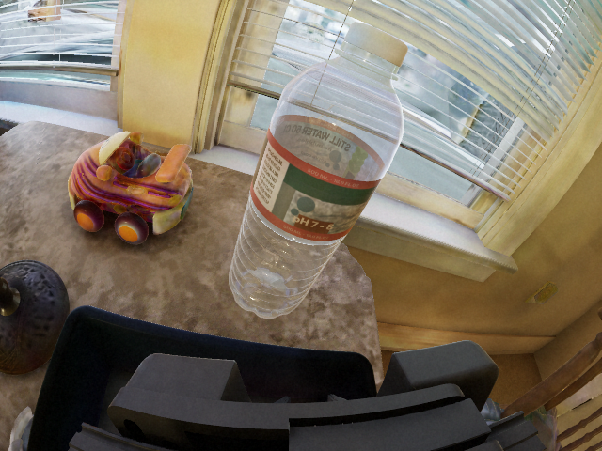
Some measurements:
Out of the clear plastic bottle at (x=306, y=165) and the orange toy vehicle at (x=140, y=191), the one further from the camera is the orange toy vehicle.
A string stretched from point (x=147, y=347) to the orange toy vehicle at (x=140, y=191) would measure twelve centimetres.
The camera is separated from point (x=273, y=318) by twenty centimetres.
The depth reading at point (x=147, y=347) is twelve centimetres.
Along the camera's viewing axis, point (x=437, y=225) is fifty centimetres out.
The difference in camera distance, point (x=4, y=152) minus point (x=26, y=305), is eight centimetres.
